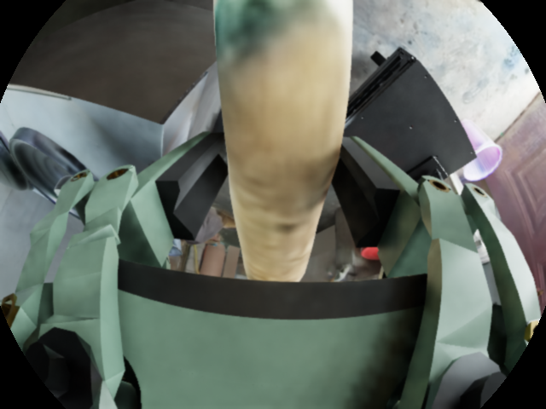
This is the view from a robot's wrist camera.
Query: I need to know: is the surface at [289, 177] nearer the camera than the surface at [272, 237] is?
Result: yep
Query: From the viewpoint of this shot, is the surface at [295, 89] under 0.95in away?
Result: nope
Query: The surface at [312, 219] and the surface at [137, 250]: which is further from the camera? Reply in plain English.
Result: Of the pair the surface at [312, 219] and the surface at [137, 250], the one farther out is the surface at [312, 219].
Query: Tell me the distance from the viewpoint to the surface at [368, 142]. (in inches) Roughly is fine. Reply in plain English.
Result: The surface at [368, 142] lies at roughly 25in from the camera.
